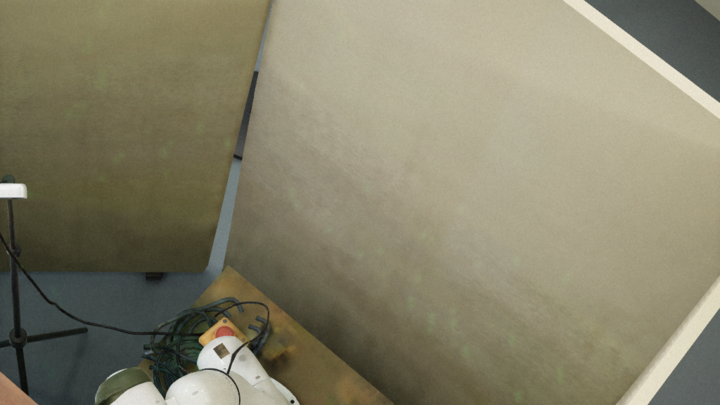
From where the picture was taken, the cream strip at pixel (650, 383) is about 3.18 m away.
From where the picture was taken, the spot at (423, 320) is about 4.73 m away.
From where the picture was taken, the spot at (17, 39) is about 4.14 m away.
